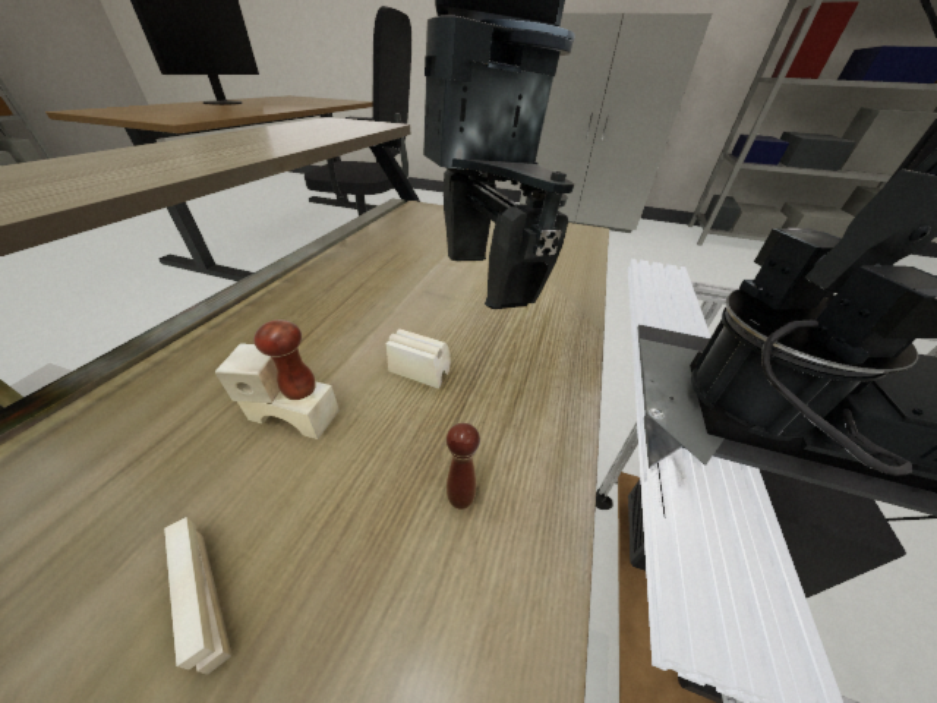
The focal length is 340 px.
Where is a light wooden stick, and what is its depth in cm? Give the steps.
Location: (186, 554)
Opposite edges: (182, 518), (196, 664)
Size in pixels = sqrt((196 - 182)**2 + (664 - 518)**2) = 147 px
True size ~ 7.0 cm
Distance from the camera = focal length * true size / size in pixels = 340 * 7.0 / 147 = 16.2 cm
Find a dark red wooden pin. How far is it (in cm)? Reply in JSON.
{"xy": [265, 339], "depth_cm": 20.7}
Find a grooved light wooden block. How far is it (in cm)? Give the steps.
Location: (428, 371)
Opposite edges: (386, 347), (449, 368)
Size in pixels = sqrt((449 - 386)**2 + (368 - 347)**2) = 66 px
True size ~ 5.7 cm
Distance from the camera = focal length * true size / size in pixels = 340 * 5.7 / 66 = 29.4 cm
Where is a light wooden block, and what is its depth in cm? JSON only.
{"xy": [319, 416], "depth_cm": 24.8}
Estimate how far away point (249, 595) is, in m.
0.177
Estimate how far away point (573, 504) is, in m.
0.220
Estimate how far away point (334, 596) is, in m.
0.178
